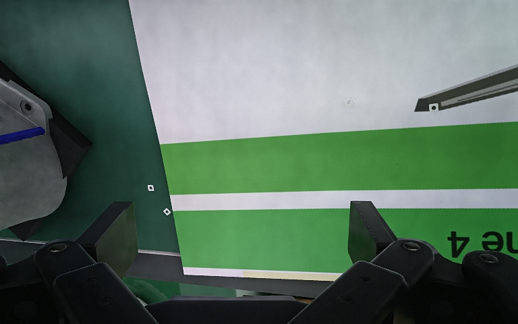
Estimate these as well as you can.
[request] How far in front of the tool tip does pixel (131, 160) sit along the tool axis, ignoring sideways offset? (in centimetres) Leave out the unit.
[reply] 26.0
[request] How far in the gripper's pointing direction does pixel (416, 12) lie beyond the fingertips? (in centimetres) Leave out the unit.
[reply] 17.1
[request] Along the approach direction, how far must the gripper still advance to reach pixel (471, 17)? (in centimetres) Leave out the unit.
[reply] 16.0
[request] How far is pixel (131, 160) laterally from where the fingertips are? (in centimetres) Leave out the unit. Positive means right.
[reply] -13.2
[request] gripper cam: up or down to line up with pixel (471, 17)?
[reply] up
